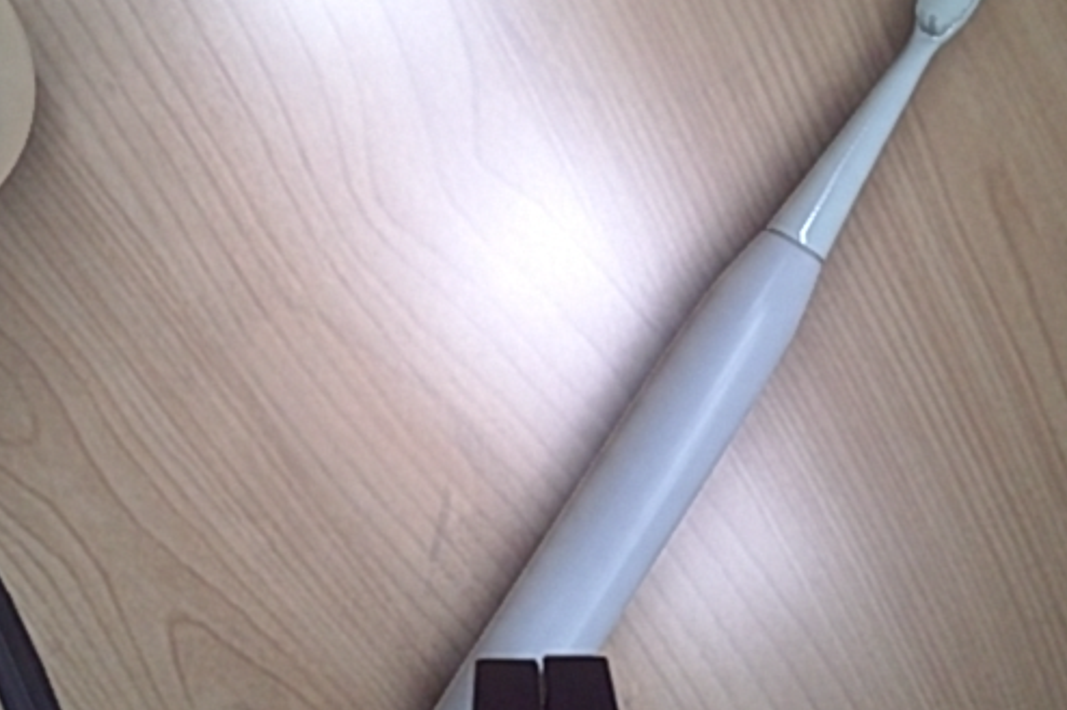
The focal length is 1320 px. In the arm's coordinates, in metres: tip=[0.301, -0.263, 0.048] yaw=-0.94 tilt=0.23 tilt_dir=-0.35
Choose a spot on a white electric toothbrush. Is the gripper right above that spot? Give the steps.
White electric toothbrush: pixel (625, 516)
Going straight down, the gripper lands at: (401, 424)
Gap right in the image ~ 0.046 m
Gap up in the image ~ -0.016 m
Image right, in the arm's axes = (cos(yaw), sin(yaw)) = (cos(-0.94), sin(-0.94)) = (0.590, -0.808)
Image up, in the arm's axes = (-sin(yaw), cos(yaw)) = (0.808, 0.590)
Move = gap right * image right + gap up * image up = 0.046 * (0.590, -0.808) + (-0.016) * (0.808, 0.590) = (0.014, -0.047) m
Goal = tip + move = (0.301, -0.263) + (0.014, -0.047) = (0.315, -0.310) m
Length of the move = sqrt(0.014**2 + (-0.047)**2) = 0.049 m
Lined up (within 0.02 m)? 0.049 >= 0.02, so no
